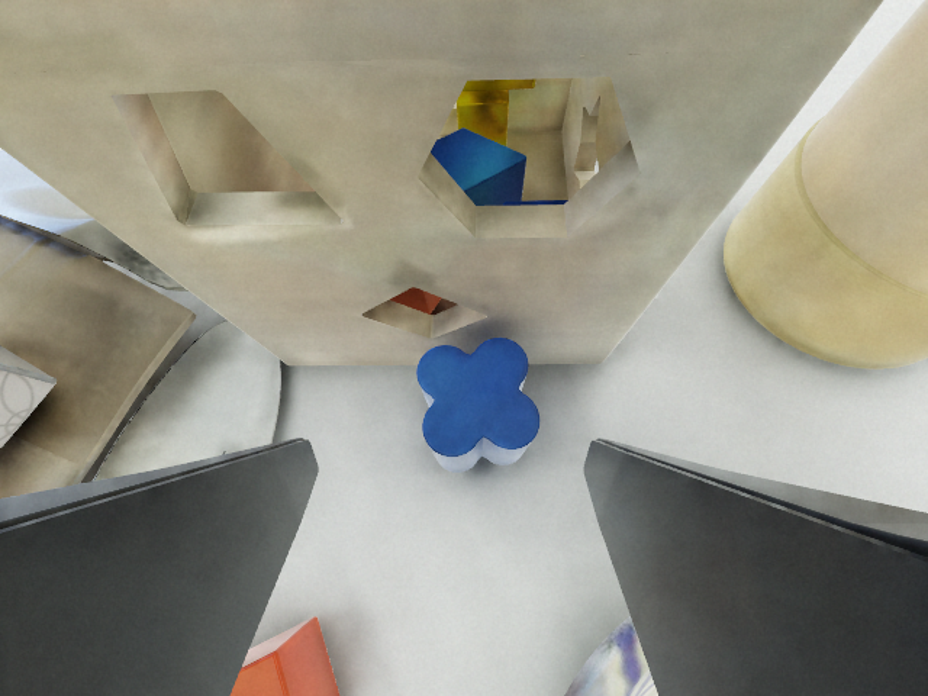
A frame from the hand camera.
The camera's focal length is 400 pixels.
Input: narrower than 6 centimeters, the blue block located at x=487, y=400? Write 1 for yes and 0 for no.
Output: 1
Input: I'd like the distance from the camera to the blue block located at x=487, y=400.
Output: 12.4 centimeters.
